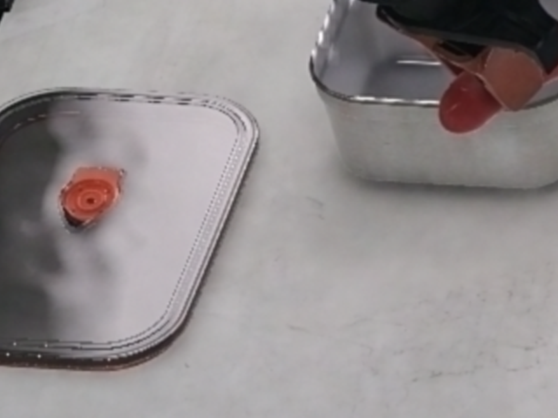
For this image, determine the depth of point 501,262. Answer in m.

2.51

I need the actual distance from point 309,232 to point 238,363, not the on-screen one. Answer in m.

0.11

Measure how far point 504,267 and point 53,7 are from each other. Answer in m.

0.37

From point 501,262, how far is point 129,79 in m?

0.28

